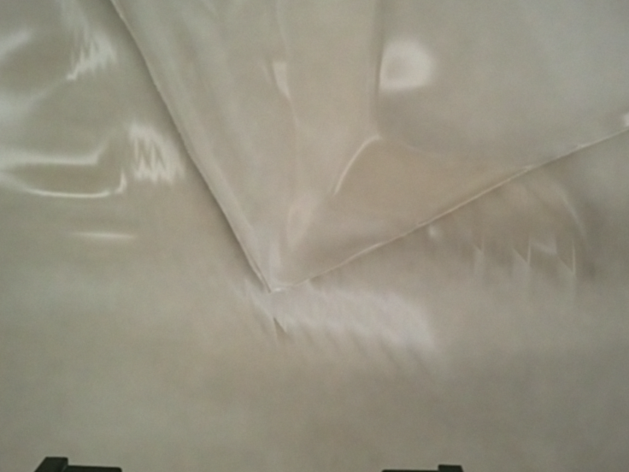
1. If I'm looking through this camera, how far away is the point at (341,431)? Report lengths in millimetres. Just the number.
383
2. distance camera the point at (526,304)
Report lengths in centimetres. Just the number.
36.1
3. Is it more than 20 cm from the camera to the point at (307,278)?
yep
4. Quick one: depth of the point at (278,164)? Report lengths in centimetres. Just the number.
33.6
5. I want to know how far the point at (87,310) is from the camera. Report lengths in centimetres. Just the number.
37.0
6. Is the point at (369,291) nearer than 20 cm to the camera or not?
nope
